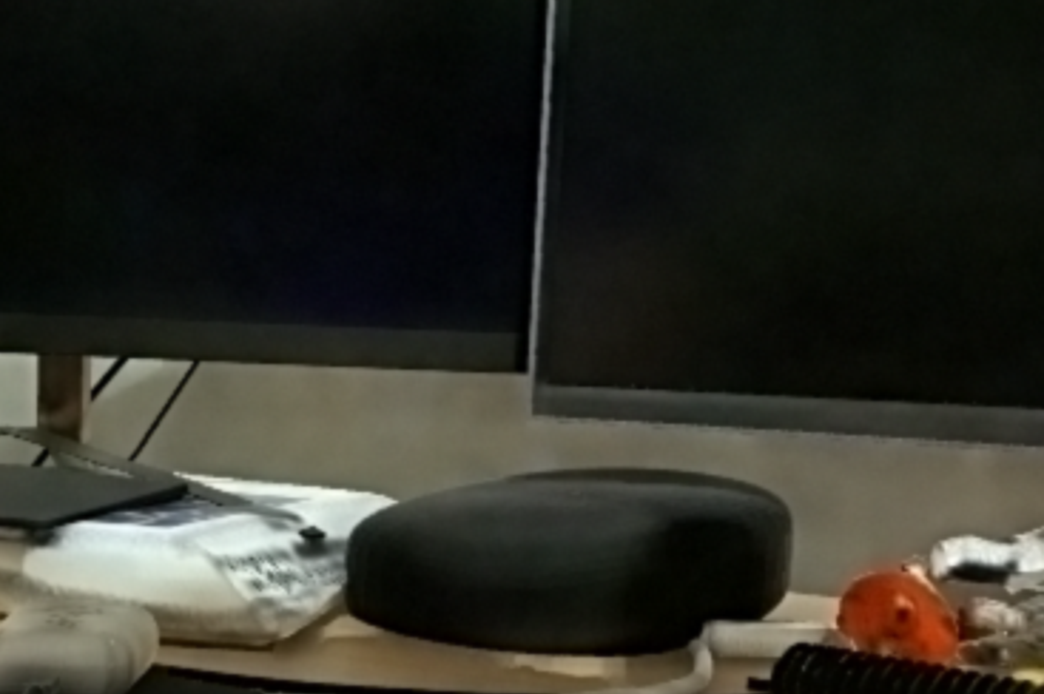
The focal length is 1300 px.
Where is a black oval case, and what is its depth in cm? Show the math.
Position in the image: (675, 570)
Opposite edges: (344, 561), (790, 561)
Apparent size = 790 − 344 = 446 px
True size ≈ 19.0 cm
Distance = focal length × true size ÷ apparent size = 1300 × 19.0 ÷ 446 = 55.4 cm
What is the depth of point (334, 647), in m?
0.51
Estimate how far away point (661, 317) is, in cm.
57.0
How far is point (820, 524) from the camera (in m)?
0.78
